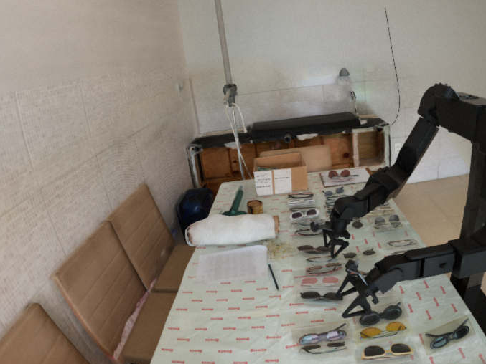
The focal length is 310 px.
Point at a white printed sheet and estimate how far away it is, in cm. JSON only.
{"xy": [255, 265], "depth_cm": 120.1}
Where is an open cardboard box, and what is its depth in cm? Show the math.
Location: (286, 176)
Endpoints: (254, 177), (306, 170)
Size in the image = √((306 - 254)² + (177 - 170)²) = 52 px
True size ≈ 30.2 cm
Distance = focal length · true size / size in the image = 310 · 30.2 / 52 = 180.0 cm
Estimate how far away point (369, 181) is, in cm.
115.3
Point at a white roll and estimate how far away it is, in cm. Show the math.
Location: (248, 226)
Endpoints: (185, 231), (279, 226)
Size in the image = √((279 - 185)² + (231 - 226)²) = 94 px
True size ≈ 44.0 cm
Distance = focal length · true size / size in the image = 310 · 44.0 / 94 = 145.1 cm
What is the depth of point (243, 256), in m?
1.268
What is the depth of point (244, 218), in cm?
142.1
